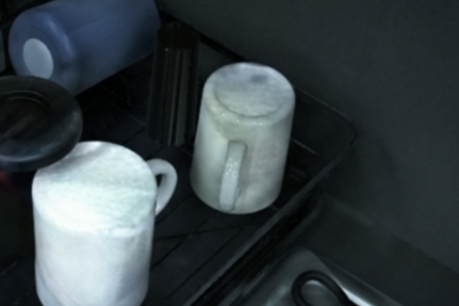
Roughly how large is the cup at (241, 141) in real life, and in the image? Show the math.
Actual size ~ 12.2 cm
Edge pixels: (230, 212), (254, 62)
Size in the image = sqrt((254 - 230)**2 + (212 - 62)**2) = 152 px
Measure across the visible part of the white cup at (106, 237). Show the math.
Actual size ~ 8.8 cm
Edge pixels: (34, 217), (152, 250)
Size in the image = sqrt((152 - 34)**2 + (250 - 217)**2) = 123 px
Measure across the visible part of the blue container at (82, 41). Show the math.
Actual size ~ 13.6 cm
Edge pixels: (12, 65), (159, 16)
Size in the image = sqrt((159 - 12)**2 + (65 - 16)**2) = 155 px
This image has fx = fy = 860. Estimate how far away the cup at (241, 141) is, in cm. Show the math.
Depth = focal length * actual size / size in the image = 860 * 12.2 / 152 = 69.0 cm
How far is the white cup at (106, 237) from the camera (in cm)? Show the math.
Depth = focal length * actual size / size in the image = 860 * 8.8 / 123 = 61.5 cm
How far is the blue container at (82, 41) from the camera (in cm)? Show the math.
Depth = focal length * actual size / size in the image = 860 * 13.6 / 155 = 75.5 cm
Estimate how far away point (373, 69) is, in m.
0.674
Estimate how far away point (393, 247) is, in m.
0.758
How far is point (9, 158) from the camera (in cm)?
56.7
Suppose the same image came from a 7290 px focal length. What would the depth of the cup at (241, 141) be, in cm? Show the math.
Depth = focal length * actual size / size in the image = 7290 * 12.2 / 152 = 585.1 cm
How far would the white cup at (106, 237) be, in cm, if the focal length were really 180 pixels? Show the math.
Depth = focal length * actual size / size in the image = 180 * 8.8 / 123 = 12.9 cm
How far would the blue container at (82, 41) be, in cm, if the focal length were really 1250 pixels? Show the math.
Depth = focal length * actual size / size in the image = 1250 * 13.6 / 155 = 109.7 cm
